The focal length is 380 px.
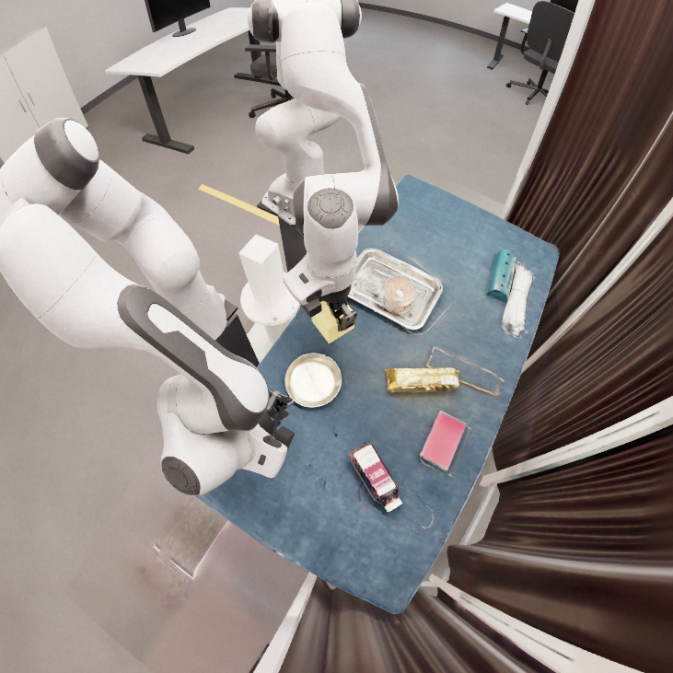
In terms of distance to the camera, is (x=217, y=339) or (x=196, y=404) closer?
(x=196, y=404)

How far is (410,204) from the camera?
1185 mm

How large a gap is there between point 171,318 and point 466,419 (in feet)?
2.315

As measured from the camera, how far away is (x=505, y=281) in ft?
3.282

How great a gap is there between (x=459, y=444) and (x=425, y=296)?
40.5 centimetres

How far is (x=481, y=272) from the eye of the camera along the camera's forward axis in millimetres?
1063

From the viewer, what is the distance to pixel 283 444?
616 mm

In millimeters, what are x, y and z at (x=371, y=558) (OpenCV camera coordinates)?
(73, 476, 726)

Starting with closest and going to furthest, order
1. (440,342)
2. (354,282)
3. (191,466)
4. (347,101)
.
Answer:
1. (191,466)
2. (347,101)
3. (440,342)
4. (354,282)

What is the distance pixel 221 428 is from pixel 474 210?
1074 mm

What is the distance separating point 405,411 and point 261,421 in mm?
372

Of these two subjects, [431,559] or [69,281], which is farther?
[431,559]

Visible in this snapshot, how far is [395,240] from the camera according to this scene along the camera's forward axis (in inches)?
43.80

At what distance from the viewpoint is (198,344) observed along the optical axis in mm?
447

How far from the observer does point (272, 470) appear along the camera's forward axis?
0.607 m

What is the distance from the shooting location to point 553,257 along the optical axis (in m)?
1.098

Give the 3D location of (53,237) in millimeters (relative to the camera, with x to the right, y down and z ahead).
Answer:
(-307, -107, 328)
